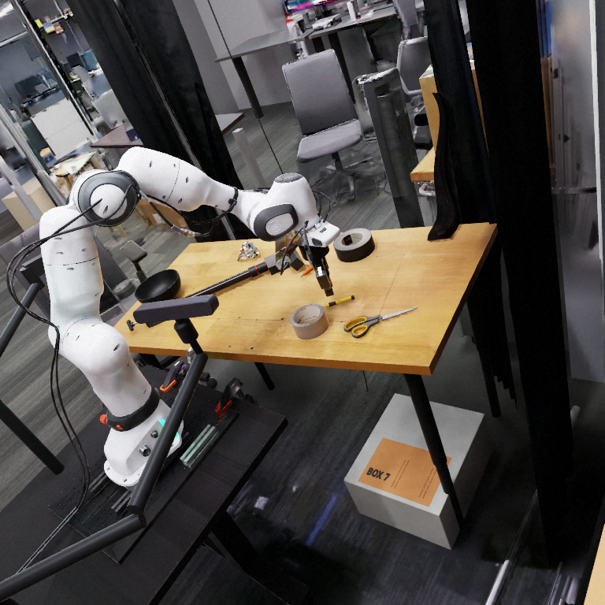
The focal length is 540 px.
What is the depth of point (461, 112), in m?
1.47
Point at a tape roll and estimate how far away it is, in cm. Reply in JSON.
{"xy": [322, 322], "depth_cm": 143.8}
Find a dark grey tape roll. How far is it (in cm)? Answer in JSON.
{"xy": [364, 246], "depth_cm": 165.4}
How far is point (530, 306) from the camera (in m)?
1.13
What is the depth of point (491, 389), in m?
1.92
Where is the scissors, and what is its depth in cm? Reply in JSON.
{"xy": [365, 324], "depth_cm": 140.4}
